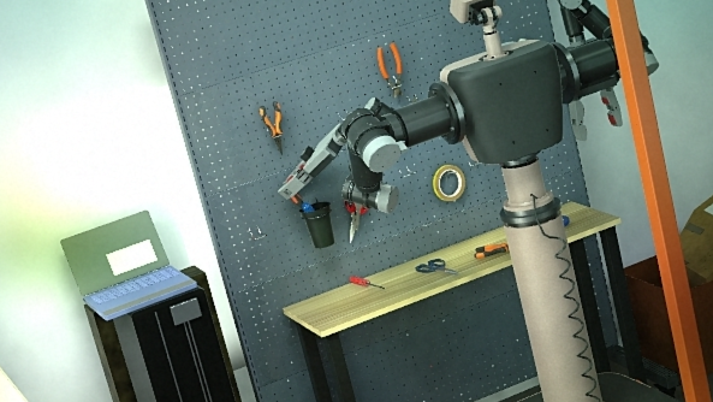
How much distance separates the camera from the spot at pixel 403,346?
16.4 ft.
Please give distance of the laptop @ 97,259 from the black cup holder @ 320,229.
2.1 ft.
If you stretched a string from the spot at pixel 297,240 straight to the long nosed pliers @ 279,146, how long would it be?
1.0 ft.
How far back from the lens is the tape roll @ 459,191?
16.3 ft.
